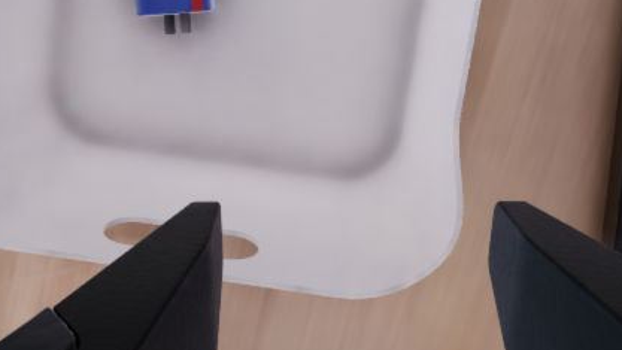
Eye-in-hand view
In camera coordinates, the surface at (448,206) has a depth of 20.3 cm.
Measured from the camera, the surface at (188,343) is 8.6 cm away.
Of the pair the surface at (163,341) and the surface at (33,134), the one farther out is the surface at (33,134).
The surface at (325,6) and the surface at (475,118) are 5.9 cm apart.
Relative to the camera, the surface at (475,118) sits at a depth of 27.0 cm.
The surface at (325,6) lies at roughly 26.1 cm from the camera.
